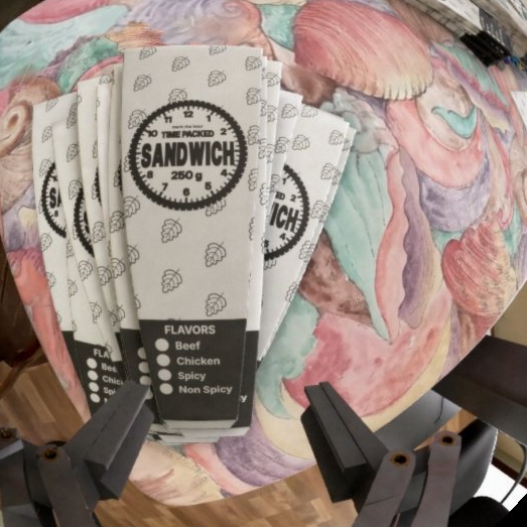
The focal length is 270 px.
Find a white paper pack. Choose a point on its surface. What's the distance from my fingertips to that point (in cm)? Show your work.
Where the fingertips would meet: at (227, 395), depth ≈ 12.1 cm
White paper pack: at (214, 165), depth ≈ 17.3 cm
Forward = object depth - fingertip depth = 17.3 - 12.1 = 5.2 cm
Right of the fingertips ≈ -0.9 cm
Down from the fingertips ≈ -12.7 cm
Straight-line distance = √(forward² + right² + down²) = √(5.2² + (-0.9)² + (-12.7)²) = 13.8 cm
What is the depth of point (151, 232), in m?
0.17
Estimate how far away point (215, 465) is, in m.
0.19
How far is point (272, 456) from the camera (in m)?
0.19
